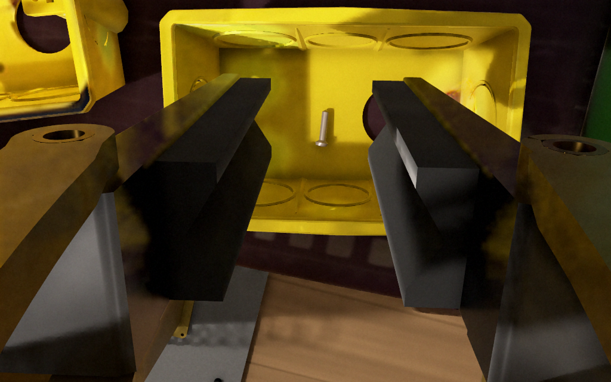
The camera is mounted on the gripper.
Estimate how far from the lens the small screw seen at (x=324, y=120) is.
Approximately 19.1 cm.

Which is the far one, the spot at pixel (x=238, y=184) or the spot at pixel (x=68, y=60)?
The spot at pixel (x=68, y=60), it's more distant.

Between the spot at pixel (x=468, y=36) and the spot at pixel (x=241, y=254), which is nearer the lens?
The spot at pixel (x=468, y=36) is the nearer one.

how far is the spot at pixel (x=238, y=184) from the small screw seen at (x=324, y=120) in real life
Just about 10.0 cm.

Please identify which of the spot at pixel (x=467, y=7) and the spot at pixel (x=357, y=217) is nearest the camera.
I'd say the spot at pixel (x=357, y=217).

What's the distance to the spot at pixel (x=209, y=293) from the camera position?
Approximately 7.1 cm.

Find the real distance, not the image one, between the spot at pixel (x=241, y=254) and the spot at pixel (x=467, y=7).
Somewhere around 12.6 cm.

